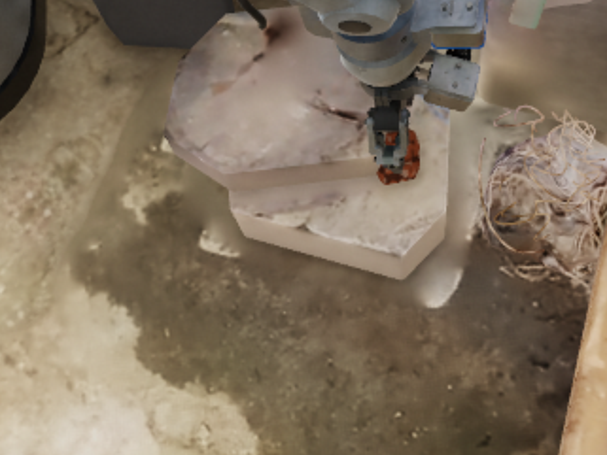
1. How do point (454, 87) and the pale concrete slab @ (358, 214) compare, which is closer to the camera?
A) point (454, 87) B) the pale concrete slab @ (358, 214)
A) point (454, 87)
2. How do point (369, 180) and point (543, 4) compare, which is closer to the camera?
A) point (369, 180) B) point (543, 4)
B) point (543, 4)
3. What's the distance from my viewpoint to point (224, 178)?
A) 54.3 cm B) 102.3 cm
B) 102.3 cm
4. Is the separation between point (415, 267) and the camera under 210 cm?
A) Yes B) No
A) Yes
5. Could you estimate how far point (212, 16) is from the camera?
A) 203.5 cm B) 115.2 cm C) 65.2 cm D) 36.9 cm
B) 115.2 cm
